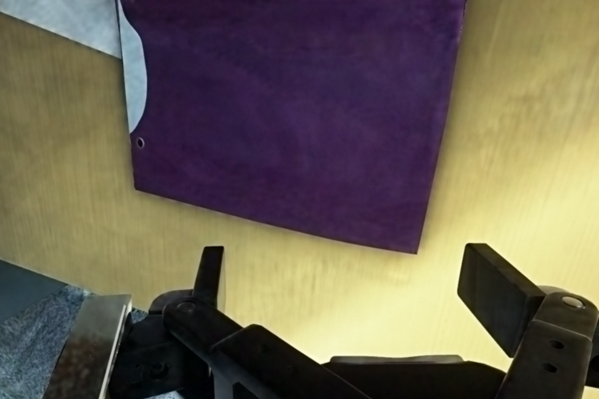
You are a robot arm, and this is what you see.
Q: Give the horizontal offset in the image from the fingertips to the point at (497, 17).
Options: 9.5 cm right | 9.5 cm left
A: 9.5 cm right
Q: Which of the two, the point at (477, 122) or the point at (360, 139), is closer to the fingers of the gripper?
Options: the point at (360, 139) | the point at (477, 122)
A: the point at (360, 139)
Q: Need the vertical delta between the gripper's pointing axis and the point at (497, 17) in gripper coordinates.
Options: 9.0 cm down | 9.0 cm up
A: 9.0 cm up
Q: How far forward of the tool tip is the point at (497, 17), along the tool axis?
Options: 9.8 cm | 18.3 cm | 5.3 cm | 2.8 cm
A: 9.8 cm
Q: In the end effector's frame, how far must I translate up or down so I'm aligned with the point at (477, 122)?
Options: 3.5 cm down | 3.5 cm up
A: 3.5 cm up
